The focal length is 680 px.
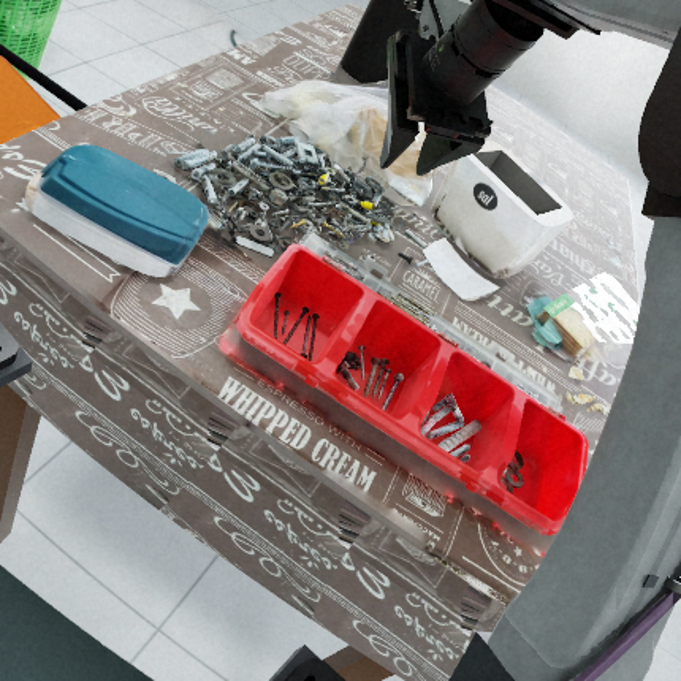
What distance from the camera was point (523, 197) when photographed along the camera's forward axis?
32.01 inches

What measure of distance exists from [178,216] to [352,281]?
15.9 cm

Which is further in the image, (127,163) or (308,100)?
(308,100)

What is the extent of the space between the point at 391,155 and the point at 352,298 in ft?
0.463

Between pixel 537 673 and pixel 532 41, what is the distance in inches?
16.46

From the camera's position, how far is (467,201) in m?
0.765

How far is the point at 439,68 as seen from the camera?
1.734 feet

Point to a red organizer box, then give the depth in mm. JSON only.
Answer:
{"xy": [566, 460], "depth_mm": 581}

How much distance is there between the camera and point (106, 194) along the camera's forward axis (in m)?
0.540

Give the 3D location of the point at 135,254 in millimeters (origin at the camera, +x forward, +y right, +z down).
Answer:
(524, -163, -68)

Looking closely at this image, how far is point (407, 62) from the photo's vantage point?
0.558 m

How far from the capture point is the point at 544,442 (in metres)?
0.593

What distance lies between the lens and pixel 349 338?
0.519 m

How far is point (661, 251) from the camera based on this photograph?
0.839 ft

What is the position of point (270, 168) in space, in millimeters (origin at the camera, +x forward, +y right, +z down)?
(680, -70, -175)

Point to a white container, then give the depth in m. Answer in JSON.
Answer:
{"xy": [483, 190], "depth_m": 0.745}

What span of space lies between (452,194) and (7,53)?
105.6 cm

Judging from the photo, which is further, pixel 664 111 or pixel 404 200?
pixel 404 200

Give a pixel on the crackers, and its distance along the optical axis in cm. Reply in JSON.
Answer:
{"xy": [585, 323], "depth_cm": 76.6}

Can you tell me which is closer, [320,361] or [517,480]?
[320,361]
